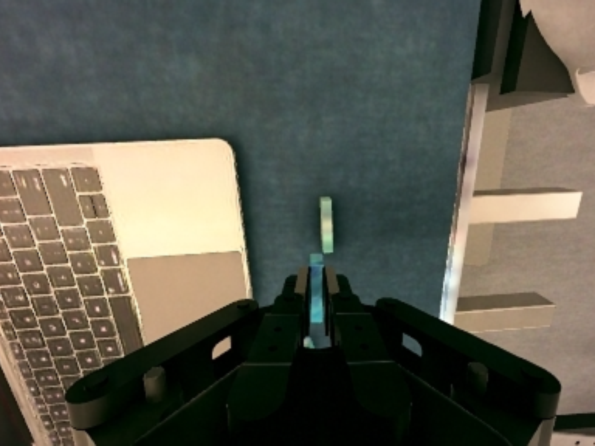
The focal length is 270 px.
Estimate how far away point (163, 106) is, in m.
0.188
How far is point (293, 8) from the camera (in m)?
0.178
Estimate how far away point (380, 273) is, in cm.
23.7
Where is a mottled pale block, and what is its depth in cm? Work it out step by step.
Pixel: (324, 229)
Endpoints: (326, 197), (326, 252)
Size in the image = 252 − 197 = 55 px
True size ≈ 4.4 cm
Depth = focal length × true size / size in the image = 270 × 4.4 / 55 = 21.6 cm
